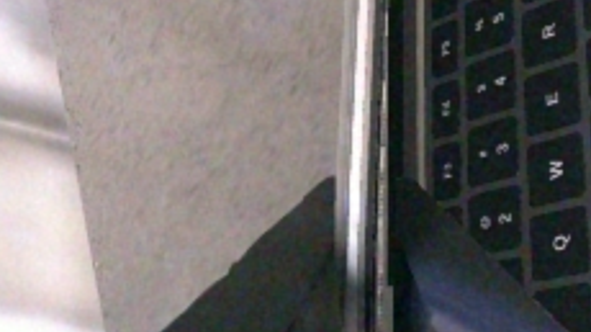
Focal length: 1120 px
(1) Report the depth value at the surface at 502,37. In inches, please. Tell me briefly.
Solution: The surface at 502,37 sits 11.1 in from the camera.
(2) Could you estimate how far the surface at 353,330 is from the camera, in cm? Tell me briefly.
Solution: The depth of the surface at 353,330 is 8.8 cm.
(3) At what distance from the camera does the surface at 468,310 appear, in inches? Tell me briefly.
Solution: The range from the camera to the surface at 468,310 is 3.1 in.
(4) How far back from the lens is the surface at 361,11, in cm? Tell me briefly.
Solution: Looking through the camera, the surface at 361,11 is about 8.7 cm away.
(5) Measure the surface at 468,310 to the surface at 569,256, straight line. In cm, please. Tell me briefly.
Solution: distance from the surface at 468,310 to the surface at 569,256 is roughly 17.8 cm
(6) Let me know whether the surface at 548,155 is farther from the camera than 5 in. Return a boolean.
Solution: true
